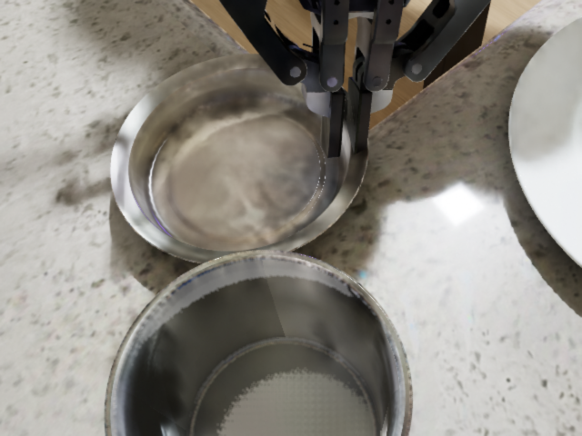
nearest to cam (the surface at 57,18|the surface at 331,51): surface at 331,51
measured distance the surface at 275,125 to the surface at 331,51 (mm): 87
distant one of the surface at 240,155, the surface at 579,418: surface at 240,155
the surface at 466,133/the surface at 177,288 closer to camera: surface at 177,288
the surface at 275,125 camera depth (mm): 360
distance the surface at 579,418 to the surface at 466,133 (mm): 161
